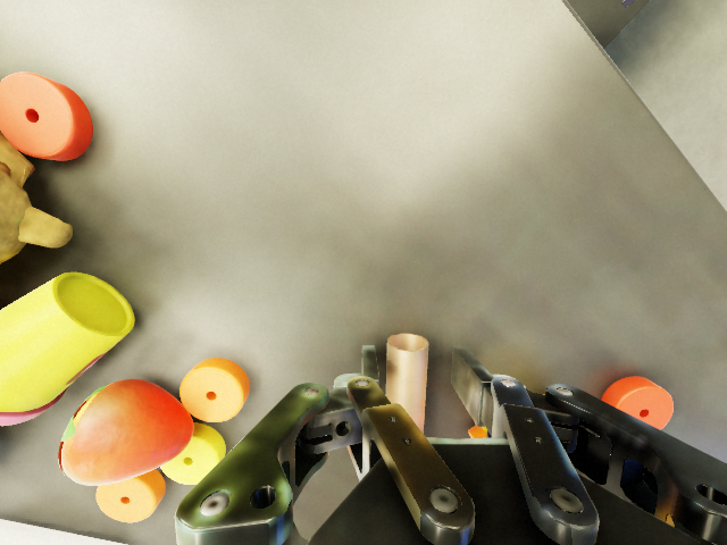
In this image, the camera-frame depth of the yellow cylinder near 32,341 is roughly 12 centimetres.
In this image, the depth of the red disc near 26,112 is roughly 13 centimetres.
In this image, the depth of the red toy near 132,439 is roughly 14 centimetres.
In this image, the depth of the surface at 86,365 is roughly 14 centimetres.
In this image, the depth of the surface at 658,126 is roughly 15 centimetres.
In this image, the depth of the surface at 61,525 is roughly 19 centimetres.
